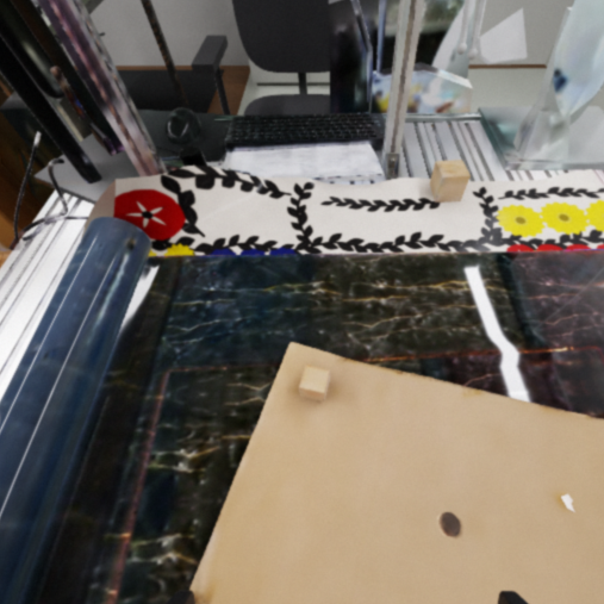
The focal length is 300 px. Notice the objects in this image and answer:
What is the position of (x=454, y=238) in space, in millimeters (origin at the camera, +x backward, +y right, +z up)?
(-515, 270, 97)

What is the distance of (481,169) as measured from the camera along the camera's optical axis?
0.633 m

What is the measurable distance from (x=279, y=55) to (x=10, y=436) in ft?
5.163

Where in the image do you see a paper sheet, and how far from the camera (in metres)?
[337,160], 0.665 metres

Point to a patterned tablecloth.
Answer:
(197,206)

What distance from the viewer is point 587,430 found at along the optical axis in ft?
0.945

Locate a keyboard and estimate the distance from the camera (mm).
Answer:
[257,129], 743 mm

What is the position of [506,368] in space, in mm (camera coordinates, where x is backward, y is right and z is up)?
(-355, 273, -94)

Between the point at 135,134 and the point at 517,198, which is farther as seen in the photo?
the point at 517,198

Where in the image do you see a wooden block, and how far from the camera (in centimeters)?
(319, 379), 33.4 centimeters

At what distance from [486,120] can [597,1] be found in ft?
0.887

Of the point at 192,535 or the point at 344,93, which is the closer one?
the point at 192,535

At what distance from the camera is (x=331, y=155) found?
2.226ft

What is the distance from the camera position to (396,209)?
572mm

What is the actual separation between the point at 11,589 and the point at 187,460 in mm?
158

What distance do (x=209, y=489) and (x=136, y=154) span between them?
47.0 centimetres

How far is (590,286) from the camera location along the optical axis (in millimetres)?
419

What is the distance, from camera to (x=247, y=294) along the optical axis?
18.85 inches

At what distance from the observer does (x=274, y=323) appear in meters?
0.440

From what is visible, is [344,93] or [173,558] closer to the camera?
[173,558]

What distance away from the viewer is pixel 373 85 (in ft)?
2.650
